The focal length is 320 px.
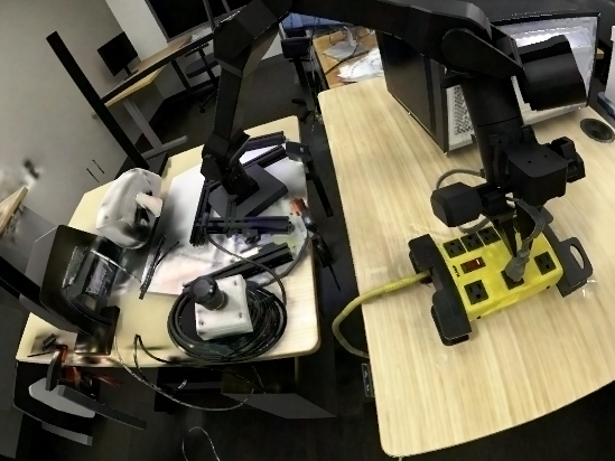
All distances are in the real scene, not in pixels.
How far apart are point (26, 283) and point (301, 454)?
1.054 metres

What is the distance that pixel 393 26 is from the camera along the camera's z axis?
0.253 meters

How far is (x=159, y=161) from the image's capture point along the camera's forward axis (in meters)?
0.909

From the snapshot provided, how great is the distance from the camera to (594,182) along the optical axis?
1.425ft

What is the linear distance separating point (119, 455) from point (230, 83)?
5.539 ft

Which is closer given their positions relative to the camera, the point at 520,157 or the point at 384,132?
the point at 520,157

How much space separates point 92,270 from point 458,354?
0.695 meters

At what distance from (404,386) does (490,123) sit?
0.318 metres

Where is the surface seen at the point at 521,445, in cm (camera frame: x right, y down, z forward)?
(74.9, 74.1, 76.9)

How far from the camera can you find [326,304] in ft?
4.531

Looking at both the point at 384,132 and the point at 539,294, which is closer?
the point at 539,294

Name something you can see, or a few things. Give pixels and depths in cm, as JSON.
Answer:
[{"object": "gray plug", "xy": [520, 264], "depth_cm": 32.2}, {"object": "emergency stop button", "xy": [233, 317], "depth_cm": 41.7}, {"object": "white curved shell", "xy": [136, 186], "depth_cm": 64.0}, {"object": "grey cable", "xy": [537, 233], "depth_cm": 27.1}]

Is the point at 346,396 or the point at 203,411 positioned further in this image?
the point at 203,411

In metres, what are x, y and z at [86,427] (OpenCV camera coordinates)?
(-1.143, 1.051, 1.190)

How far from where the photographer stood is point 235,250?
59.7 cm

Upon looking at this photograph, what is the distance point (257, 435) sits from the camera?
3.550ft

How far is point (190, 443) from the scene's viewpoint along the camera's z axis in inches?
43.66

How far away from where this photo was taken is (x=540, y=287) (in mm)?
355
